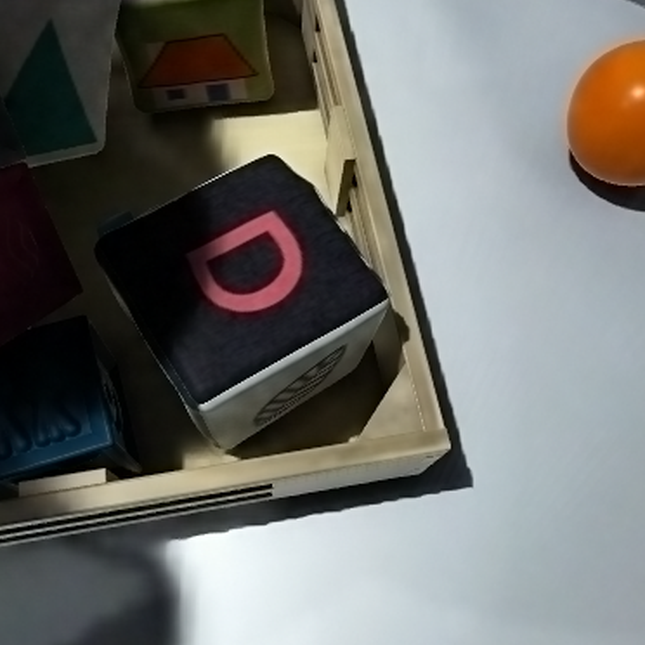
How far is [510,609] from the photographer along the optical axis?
26.9 centimetres

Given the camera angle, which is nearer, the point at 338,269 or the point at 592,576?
the point at 338,269

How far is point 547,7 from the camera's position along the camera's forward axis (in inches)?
16.22

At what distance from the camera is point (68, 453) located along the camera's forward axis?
224 millimetres

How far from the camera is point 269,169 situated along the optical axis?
0.242 metres

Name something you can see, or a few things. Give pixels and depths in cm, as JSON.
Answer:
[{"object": "orange fruit", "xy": [631, 85], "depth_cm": 30.6}, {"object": "small multicoloured box", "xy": [208, 30], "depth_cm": 30.1}]

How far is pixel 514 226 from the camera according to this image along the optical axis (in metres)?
0.345

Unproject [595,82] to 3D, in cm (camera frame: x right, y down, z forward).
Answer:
(13.4, -11.8, 32.0)

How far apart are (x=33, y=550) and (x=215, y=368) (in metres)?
0.127

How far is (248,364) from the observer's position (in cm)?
21.5

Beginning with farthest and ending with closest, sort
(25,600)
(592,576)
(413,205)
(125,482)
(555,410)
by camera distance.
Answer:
(413,205)
(555,410)
(592,576)
(25,600)
(125,482)

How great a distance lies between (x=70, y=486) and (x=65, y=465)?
14 millimetres

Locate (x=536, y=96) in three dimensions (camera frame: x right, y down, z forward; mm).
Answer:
(126, -133, 383)

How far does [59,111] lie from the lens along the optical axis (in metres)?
0.276

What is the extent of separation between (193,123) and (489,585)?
0.892 ft

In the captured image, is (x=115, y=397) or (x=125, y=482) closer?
(x=125, y=482)

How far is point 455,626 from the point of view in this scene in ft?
0.869

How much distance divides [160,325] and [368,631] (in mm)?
153
